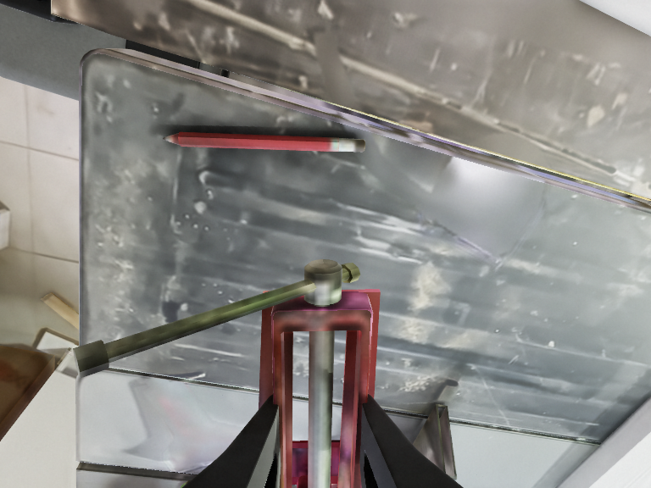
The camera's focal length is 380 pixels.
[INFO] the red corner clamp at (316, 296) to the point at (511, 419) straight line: 36.7 cm
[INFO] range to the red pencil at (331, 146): 22.6 cm
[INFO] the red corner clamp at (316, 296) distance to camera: 8.9 cm
